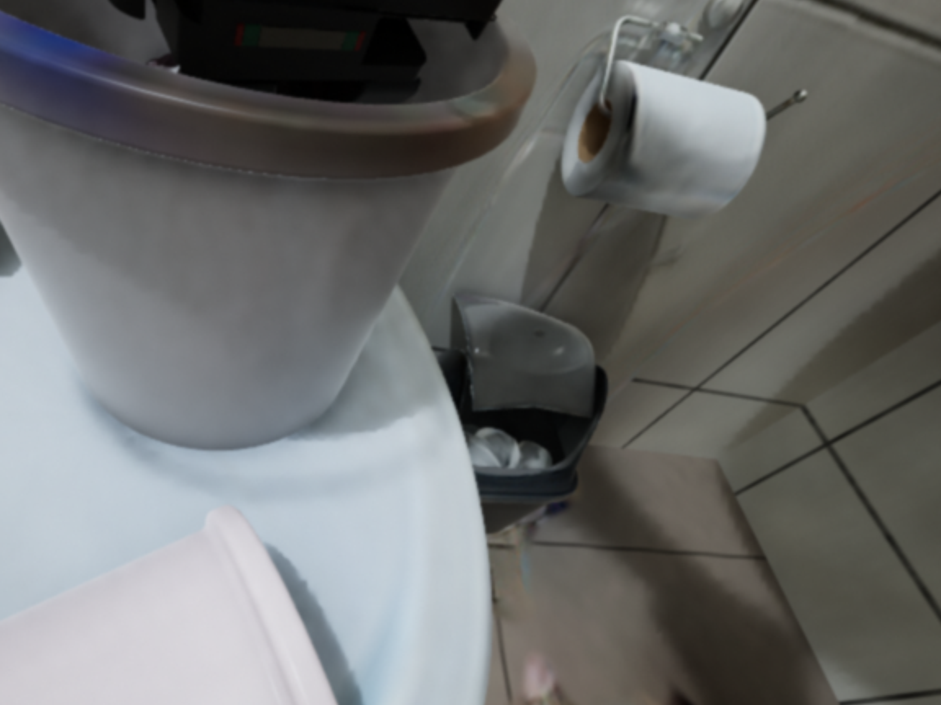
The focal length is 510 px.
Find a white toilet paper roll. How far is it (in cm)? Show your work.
Location: (667, 147)
Endpoints: (570, 121), (754, 167)
Size in the image = √((754 - 570)² + (167 - 121)²) = 190 px
True size ≈ 13.4 cm
Distance from the camera = focal length · true size / size in the image = 510 · 13.4 / 190 = 36.0 cm
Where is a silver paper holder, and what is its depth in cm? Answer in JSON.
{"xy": [677, 31], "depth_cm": 37.0}
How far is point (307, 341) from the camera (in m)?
0.179
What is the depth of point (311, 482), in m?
0.238
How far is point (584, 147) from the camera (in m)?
0.399
